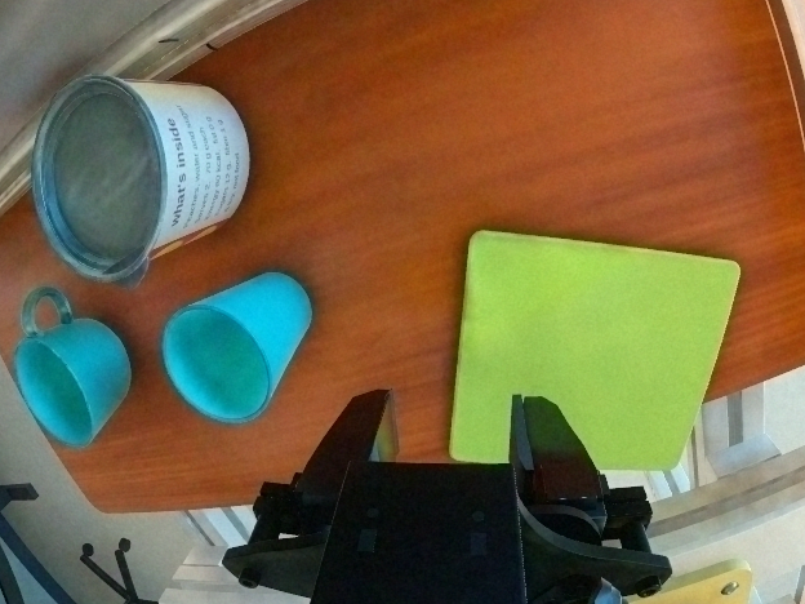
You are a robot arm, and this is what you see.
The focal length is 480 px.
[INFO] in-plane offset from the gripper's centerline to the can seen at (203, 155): left by 79 millimetres and up by 83 millimetres
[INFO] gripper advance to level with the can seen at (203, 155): 17 millimetres
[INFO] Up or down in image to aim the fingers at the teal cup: up
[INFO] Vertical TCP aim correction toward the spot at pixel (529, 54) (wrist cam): up
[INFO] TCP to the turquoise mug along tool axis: 25 millimetres
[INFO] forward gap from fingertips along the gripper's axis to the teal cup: 14 millimetres
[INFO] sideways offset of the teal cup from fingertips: left by 86 millimetres
